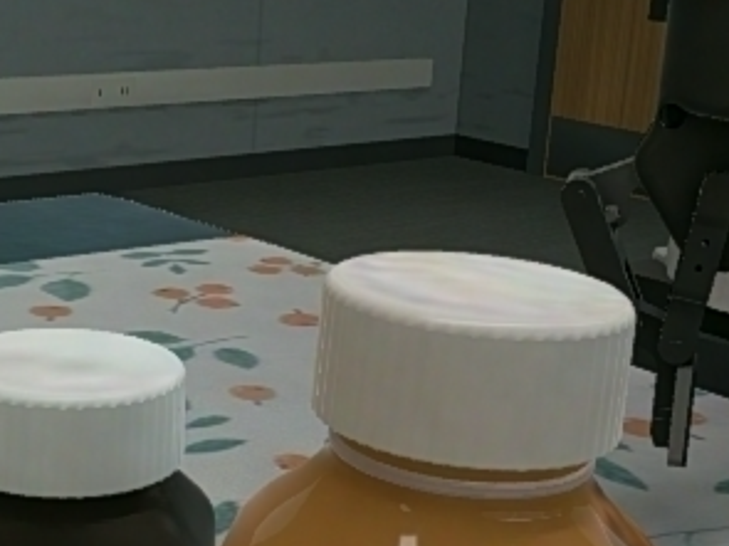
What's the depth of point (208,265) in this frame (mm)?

960 millimetres

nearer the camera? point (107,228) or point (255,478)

point (255,478)

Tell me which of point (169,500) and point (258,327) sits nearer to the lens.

point (169,500)

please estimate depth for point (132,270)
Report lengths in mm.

937 millimetres

